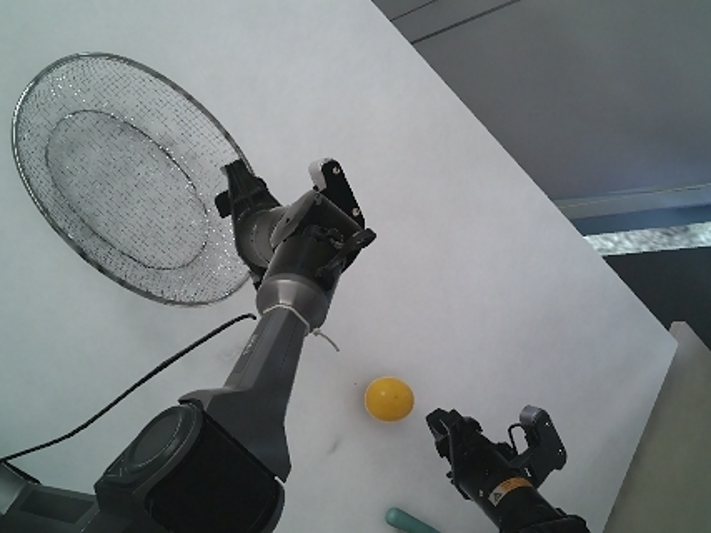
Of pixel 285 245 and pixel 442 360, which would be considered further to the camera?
pixel 442 360

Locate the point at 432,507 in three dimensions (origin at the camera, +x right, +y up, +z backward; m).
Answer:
(0.104, -0.328, -1.277)

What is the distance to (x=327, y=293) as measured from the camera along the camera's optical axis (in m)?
0.72

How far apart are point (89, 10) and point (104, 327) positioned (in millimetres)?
350

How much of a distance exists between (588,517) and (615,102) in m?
0.83

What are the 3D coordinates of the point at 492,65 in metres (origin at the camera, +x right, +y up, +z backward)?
(0.283, 0.416, -1.938)

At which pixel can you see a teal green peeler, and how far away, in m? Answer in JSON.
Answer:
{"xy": [393, 517], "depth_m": 1.216}

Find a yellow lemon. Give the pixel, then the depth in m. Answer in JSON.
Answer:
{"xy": [397, 402], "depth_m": 1.181}

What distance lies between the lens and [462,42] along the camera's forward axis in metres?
1.93

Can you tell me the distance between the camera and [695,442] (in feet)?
5.37

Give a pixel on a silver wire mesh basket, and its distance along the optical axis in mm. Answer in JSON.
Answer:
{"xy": [14, 129], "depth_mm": 920}

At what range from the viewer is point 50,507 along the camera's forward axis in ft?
2.30

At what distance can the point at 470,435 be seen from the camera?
101.8 cm

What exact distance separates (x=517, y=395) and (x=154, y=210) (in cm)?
61.6

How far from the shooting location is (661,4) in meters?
1.58

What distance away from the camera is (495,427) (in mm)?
1353

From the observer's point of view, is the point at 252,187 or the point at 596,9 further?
the point at 596,9

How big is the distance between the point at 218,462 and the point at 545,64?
56.65 inches

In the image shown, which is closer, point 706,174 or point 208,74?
point 208,74

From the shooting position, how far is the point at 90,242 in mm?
1028
